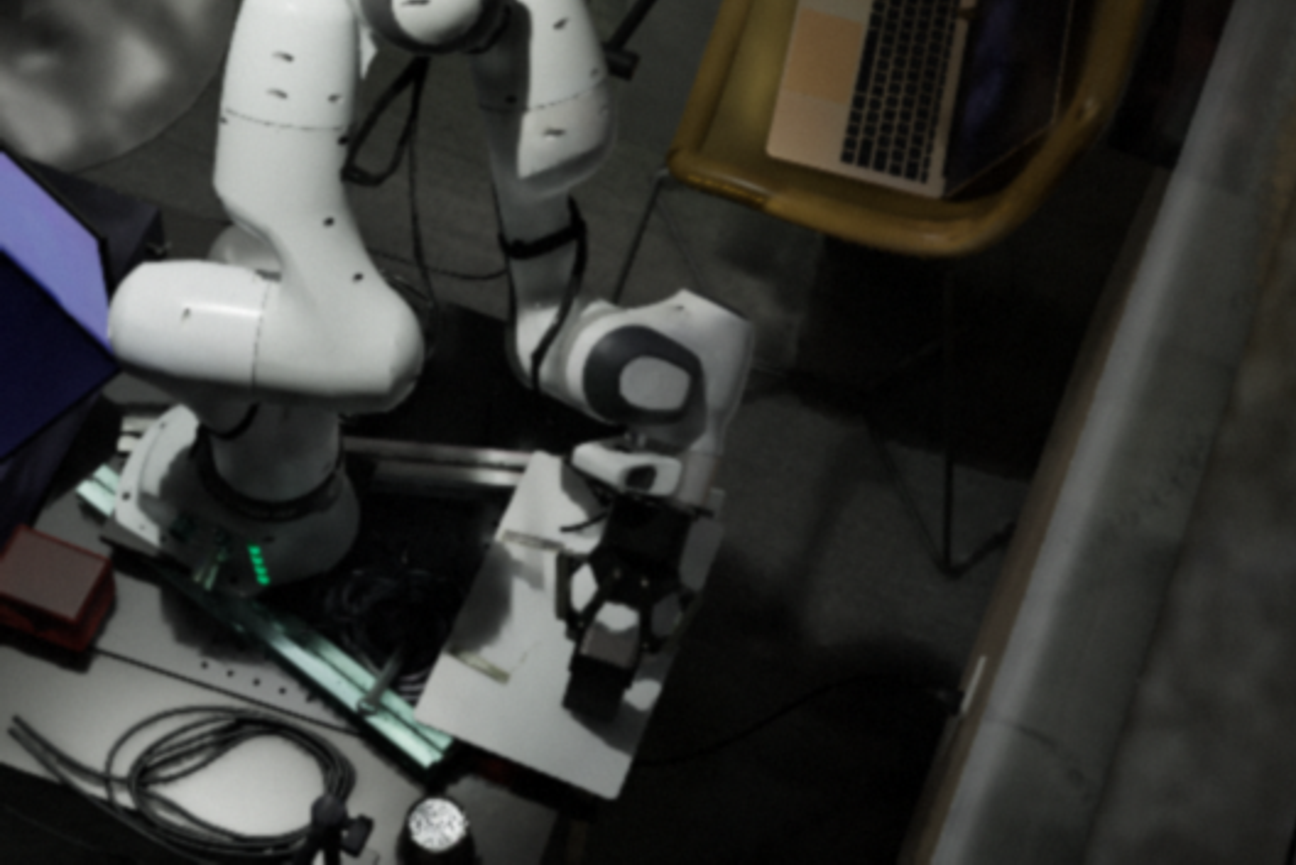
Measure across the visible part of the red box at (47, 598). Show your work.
Actual size ≈ 8.9 cm
Opposite edges: (34, 634), (69, 544)
Size in pixels = √((69 - 34)² + (634 - 544)²) = 97 px
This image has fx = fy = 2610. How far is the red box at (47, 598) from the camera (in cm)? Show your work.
Distance = focal length × actual size / size in pixels = 2610 × 8.9 / 97 = 239.5 cm
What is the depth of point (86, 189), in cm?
251.7
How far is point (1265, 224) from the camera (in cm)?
142.3
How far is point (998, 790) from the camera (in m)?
1.865
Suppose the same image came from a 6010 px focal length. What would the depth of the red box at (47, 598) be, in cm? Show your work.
Distance = focal length × actual size / size in pixels = 6010 × 8.9 / 97 = 551.4 cm
